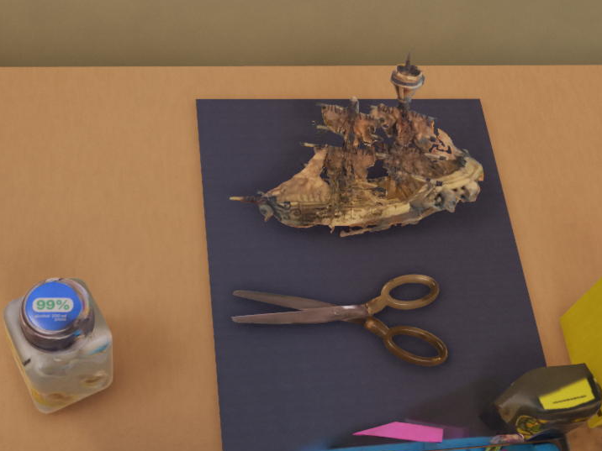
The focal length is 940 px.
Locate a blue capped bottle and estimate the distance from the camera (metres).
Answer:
[92, 376], 0.595 metres

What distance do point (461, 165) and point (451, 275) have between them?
3.32 inches

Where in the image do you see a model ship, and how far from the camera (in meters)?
(450,183), 0.684 meters

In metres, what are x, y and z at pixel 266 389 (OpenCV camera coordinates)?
(-0.024, 0.111, 0.645)

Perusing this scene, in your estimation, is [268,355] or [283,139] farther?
[283,139]

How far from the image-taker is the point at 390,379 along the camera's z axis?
0.662m

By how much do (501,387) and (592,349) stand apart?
2.72 inches

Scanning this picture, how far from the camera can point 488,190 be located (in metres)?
0.750

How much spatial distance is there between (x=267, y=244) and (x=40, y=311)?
20.4 cm

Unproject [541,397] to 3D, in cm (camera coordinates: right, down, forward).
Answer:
(16.0, 11.4, 62.2)

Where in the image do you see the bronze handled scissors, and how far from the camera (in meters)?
[318, 312], 0.667 meters

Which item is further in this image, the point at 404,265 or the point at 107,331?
the point at 404,265

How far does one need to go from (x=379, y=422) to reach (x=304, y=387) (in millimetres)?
56

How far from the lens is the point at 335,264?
0.697 metres

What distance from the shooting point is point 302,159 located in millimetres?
735

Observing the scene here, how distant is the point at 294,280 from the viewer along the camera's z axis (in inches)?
27.00

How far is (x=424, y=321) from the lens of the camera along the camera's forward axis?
2.253ft

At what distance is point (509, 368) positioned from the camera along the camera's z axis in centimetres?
68.0

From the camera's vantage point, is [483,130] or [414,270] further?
[483,130]

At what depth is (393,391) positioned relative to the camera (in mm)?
658
